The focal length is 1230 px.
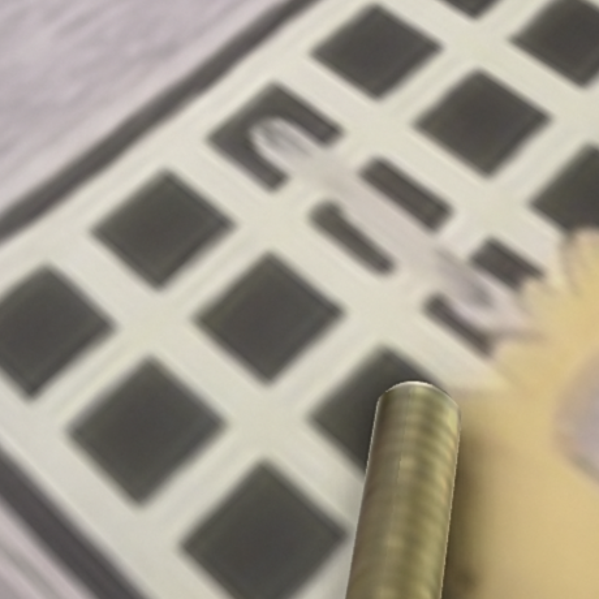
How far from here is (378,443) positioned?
0.137m

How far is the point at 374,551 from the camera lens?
0.421 feet

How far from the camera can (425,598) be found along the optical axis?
0.126 m

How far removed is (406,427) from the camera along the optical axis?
0.136 meters

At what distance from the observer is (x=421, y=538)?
12.9cm

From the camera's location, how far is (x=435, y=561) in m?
0.129

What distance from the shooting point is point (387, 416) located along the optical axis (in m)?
0.138
